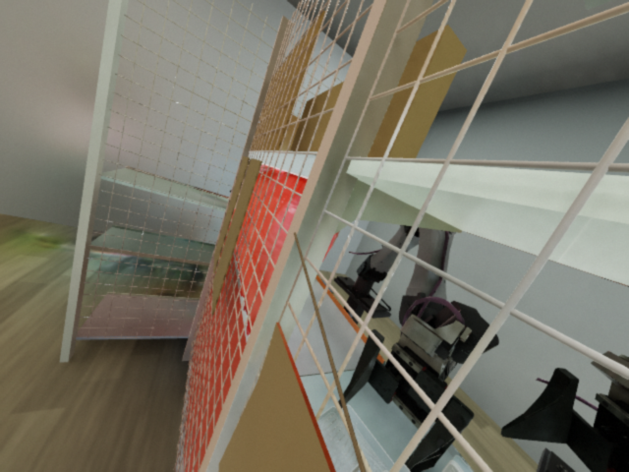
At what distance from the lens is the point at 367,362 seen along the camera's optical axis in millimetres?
305

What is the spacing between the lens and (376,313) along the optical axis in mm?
685

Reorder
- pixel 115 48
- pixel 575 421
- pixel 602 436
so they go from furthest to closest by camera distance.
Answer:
pixel 115 48
pixel 575 421
pixel 602 436

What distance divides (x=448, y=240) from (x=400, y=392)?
0.304m

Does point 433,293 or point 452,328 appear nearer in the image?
point 452,328

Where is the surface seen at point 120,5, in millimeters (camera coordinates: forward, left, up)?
(698, 659, 783)

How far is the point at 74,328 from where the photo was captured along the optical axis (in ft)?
3.261

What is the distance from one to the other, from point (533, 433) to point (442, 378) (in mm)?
129

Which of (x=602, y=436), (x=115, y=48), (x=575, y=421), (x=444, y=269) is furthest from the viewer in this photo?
(x=115, y=48)

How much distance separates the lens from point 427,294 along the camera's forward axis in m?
0.400

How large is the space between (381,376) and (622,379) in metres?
0.250

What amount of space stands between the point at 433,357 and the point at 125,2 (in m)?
1.347

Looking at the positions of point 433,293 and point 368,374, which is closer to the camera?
point 368,374

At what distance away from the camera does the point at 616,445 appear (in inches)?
9.30

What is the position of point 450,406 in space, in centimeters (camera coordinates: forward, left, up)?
(23.2, -15.4, -19.3)

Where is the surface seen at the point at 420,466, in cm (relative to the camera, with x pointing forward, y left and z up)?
(25.3, -13.0, -28.4)

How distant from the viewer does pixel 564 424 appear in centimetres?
27.6

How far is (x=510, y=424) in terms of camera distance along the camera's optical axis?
28.7 cm

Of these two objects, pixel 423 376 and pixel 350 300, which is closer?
pixel 423 376

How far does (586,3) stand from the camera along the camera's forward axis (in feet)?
1.041

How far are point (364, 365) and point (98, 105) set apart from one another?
1191mm

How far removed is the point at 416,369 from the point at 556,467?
37.9 cm

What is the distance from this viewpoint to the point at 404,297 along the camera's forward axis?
0.441m
